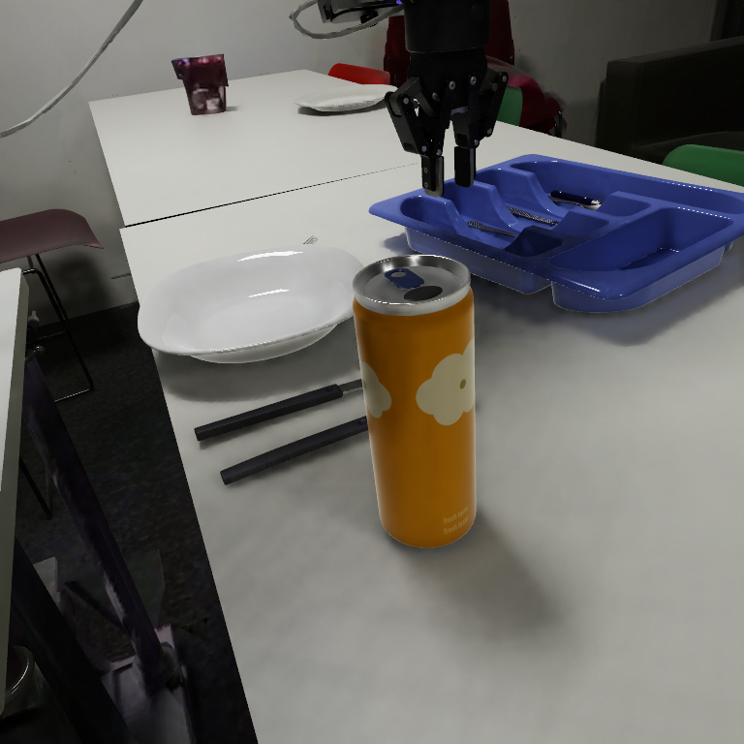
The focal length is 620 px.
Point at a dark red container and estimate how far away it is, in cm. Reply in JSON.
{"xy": [211, 80], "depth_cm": 158.8}
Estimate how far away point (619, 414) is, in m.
0.438
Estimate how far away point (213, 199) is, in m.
0.979
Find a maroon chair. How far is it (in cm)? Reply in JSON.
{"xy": [22, 236], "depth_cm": 191.6}
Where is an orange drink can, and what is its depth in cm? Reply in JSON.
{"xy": [420, 345], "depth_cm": 27.8}
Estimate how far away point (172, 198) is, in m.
1.006
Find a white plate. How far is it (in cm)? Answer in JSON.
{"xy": [192, 298], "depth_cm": 62.4}
